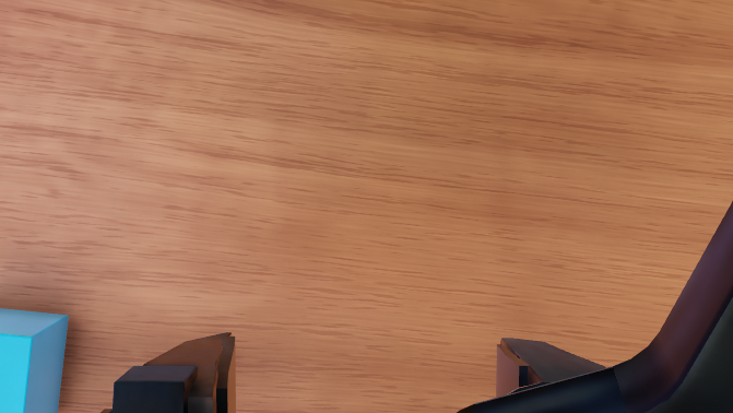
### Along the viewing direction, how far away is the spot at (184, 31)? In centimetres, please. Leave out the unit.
25.2

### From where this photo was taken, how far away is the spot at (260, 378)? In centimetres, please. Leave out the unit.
25.9

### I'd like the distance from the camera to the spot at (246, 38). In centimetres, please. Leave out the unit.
25.3

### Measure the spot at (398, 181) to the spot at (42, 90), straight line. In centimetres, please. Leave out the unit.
10.3

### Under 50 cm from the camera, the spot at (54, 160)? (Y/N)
Y

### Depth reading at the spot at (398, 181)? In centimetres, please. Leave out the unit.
25.6

